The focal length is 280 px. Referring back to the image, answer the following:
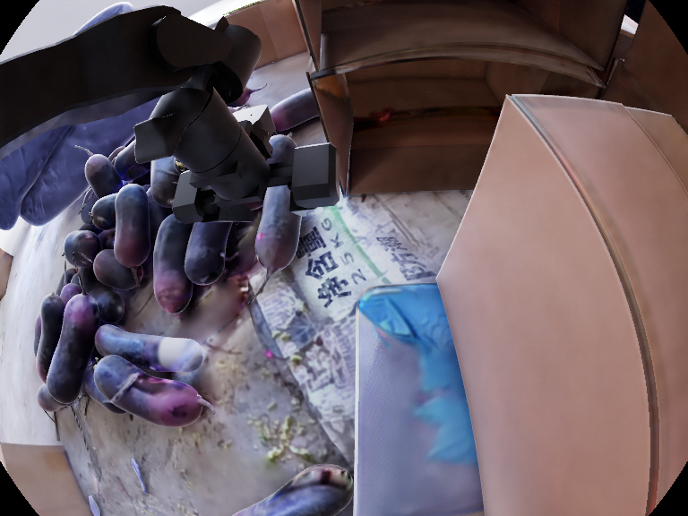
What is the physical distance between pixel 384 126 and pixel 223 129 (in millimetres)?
337

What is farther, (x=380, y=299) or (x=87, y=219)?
(x=87, y=219)

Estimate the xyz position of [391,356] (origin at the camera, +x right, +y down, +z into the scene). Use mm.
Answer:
(36, 75, 197)

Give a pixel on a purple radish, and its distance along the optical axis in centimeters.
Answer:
[279, 227], 32.5 centimeters

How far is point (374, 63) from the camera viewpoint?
19.3 centimetres

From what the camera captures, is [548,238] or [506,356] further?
[506,356]

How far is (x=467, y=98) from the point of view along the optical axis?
1.452 ft

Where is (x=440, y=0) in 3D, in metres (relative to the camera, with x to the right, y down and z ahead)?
(0.142, -0.379, 0.260)

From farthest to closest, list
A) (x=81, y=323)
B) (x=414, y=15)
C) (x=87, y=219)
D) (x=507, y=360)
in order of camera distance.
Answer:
(x=87, y=219) → (x=81, y=323) → (x=414, y=15) → (x=507, y=360)

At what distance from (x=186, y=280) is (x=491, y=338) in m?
0.366

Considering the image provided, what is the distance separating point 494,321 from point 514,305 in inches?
0.99

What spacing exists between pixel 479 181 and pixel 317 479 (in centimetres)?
27.6

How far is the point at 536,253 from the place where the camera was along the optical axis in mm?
73

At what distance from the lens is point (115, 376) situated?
23.7 centimetres

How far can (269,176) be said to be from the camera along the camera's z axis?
0.249 m

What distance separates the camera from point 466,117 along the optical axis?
16.51 inches

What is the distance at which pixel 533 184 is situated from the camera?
6.6 cm

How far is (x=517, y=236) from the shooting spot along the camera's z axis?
0.272ft
